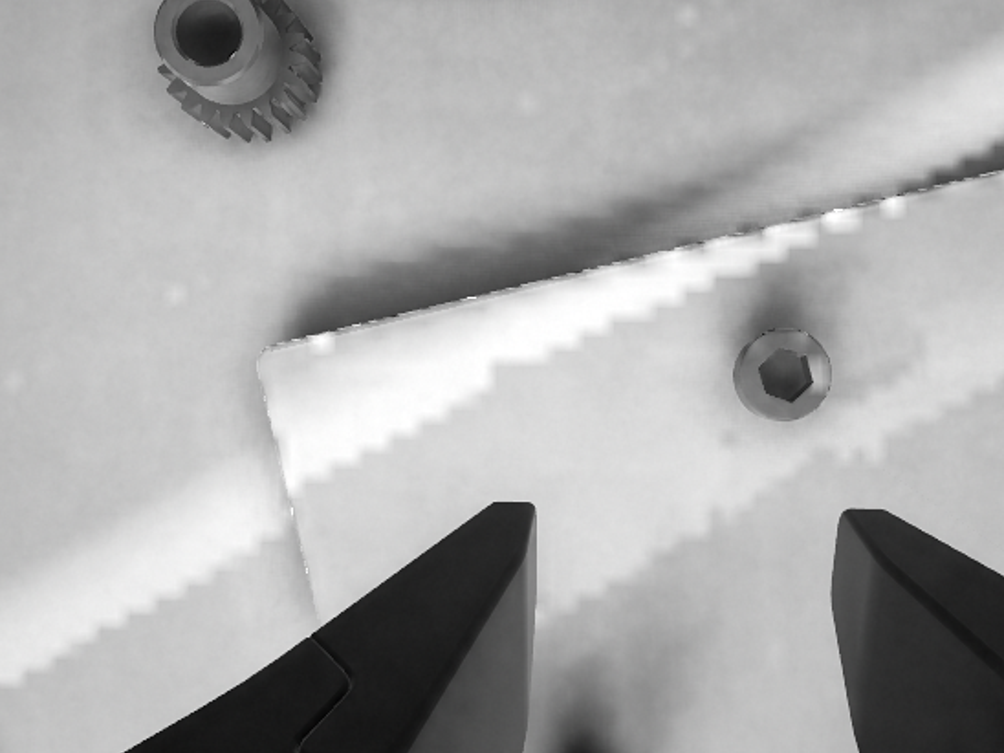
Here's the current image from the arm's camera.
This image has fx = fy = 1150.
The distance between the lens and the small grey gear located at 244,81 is 16.7 cm.
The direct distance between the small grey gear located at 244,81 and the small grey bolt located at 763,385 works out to 8.7 cm.
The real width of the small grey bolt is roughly 1.4 cm.
